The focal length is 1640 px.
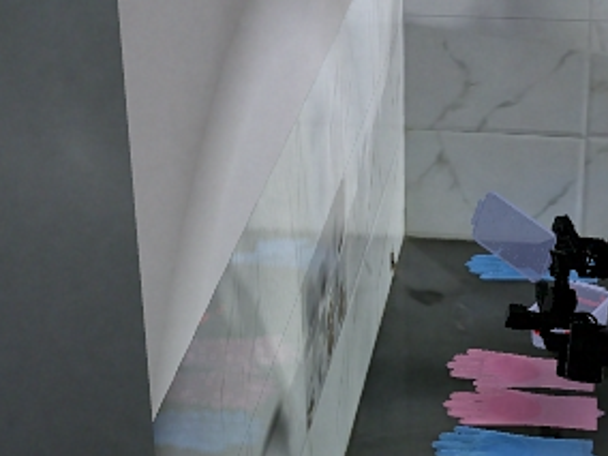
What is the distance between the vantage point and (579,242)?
381.0 centimetres

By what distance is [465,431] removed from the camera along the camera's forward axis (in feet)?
11.19

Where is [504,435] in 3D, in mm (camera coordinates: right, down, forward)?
(415, 430, 3387)

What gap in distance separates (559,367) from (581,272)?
1.370 ft

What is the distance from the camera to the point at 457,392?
3541mm

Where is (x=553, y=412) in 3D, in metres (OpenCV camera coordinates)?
(0.531, 0.392, 3.475)

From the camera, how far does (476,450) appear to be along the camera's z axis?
3340 mm

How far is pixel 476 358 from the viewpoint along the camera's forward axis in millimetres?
3668

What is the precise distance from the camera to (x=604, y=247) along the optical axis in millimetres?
3787

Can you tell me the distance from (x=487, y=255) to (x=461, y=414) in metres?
0.73

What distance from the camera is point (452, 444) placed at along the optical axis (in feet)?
11.04

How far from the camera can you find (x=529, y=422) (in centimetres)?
343.9
